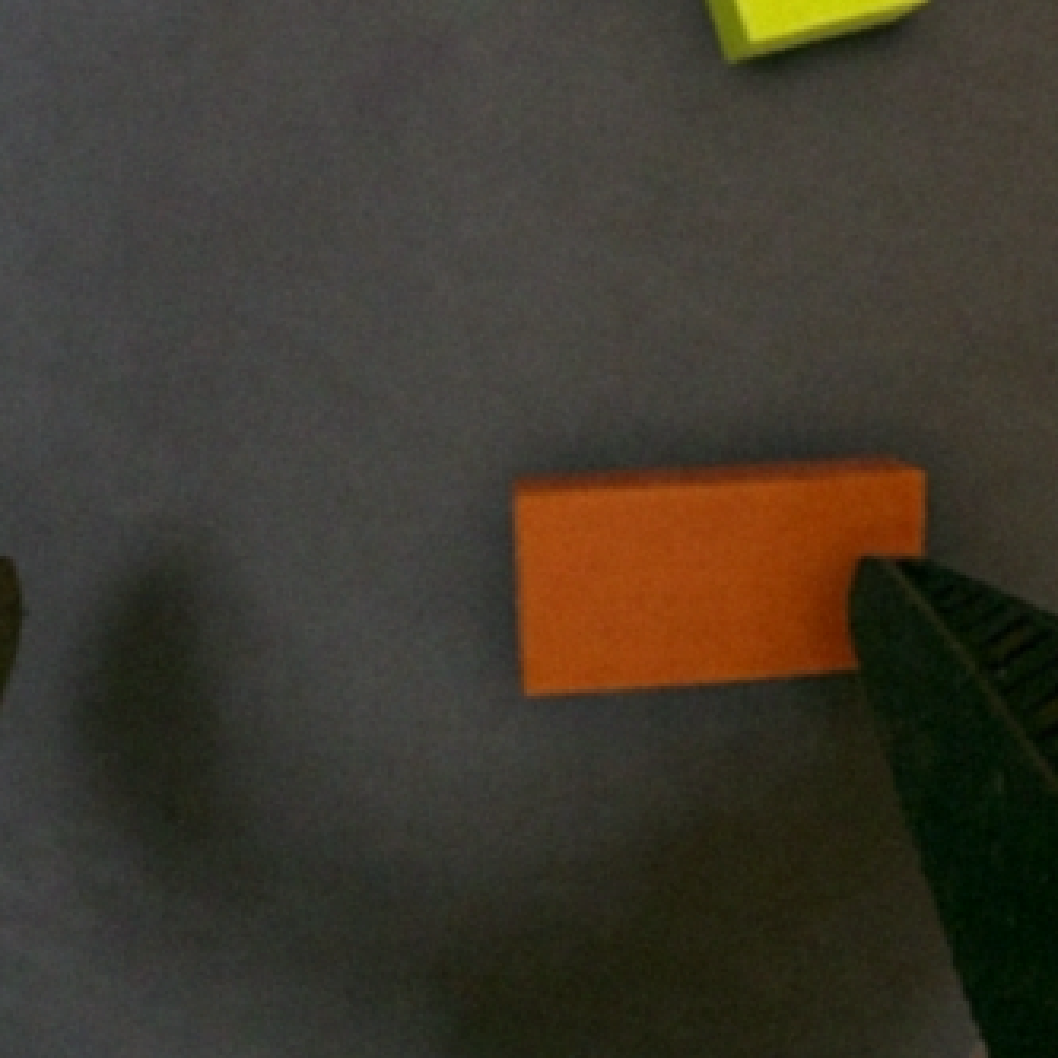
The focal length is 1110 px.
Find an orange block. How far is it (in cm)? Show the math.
Location: (741, 602)
Endpoints: (715, 467), (727, 679)
Span in the image = √((727 − 715)² + (679 − 467)²) = 212 px
Actual span ≈ 3.0 cm
Depth = focal length × actual span ÷ span in the image = 1110 × 3.0 ÷ 212 = 15.7 cm
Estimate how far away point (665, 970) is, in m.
0.166
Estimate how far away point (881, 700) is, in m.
0.108
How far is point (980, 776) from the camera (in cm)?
8.6
